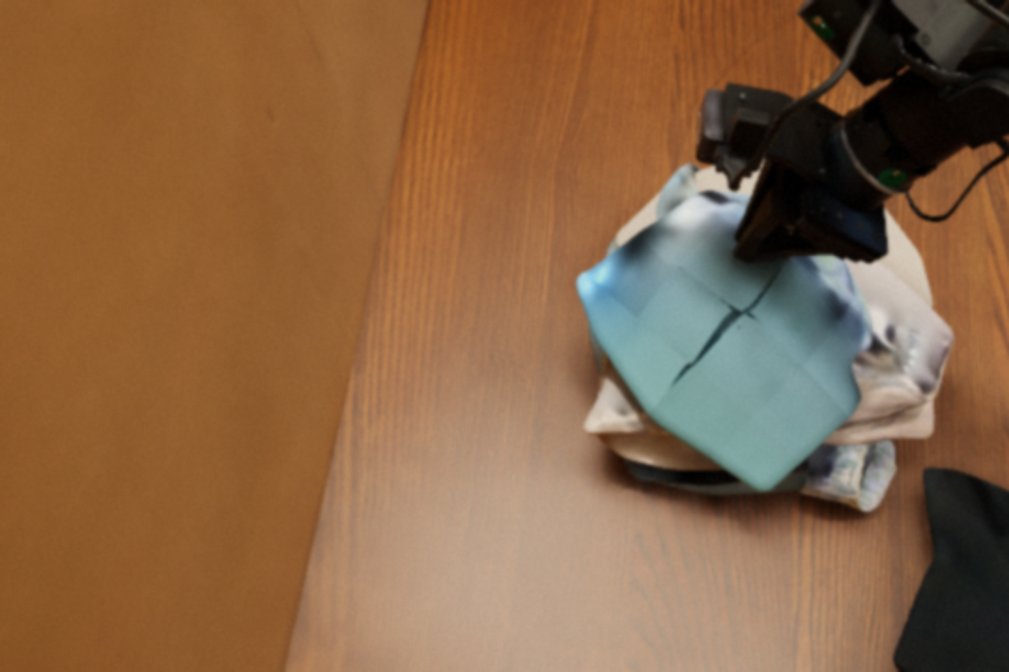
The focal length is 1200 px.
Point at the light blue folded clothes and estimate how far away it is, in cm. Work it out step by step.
Location: (718, 320)
Edge pixels: (659, 219), (822, 442)
Span in pixels = sqrt((822 - 659)**2 + (442 - 219)**2) = 276 px
True span ~ 19.7 cm
Depth = focal length * true span / span in pixels = 1200 * 19.7 / 276 = 85.7 cm
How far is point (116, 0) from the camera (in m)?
0.63
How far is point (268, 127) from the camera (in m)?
0.83
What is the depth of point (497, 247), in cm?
106.6
